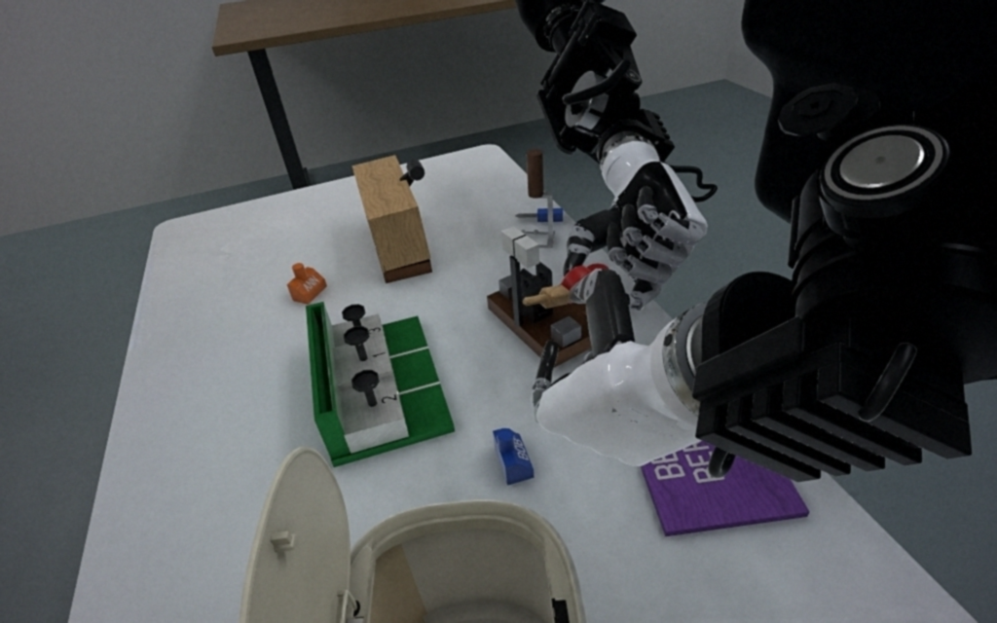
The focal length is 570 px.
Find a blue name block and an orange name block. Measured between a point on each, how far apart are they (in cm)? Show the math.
Blue name block: at (510, 456), depth: about 47.2 cm
Orange name block: at (311, 284), depth: about 70.7 cm
Difference in the image plane: about 28.8 cm
Depth difference = 70.7 - 47.2 = 23.5 cm
Distance = sqrt(difference in the image plane^2 + depth difference^2) = sqrt(28.8^2 + 23.5^2) = 37.2 cm
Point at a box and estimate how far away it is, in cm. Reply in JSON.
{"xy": [405, 258], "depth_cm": 71.1}
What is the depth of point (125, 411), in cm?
58.4
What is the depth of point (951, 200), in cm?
13.3
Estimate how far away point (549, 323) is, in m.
0.610
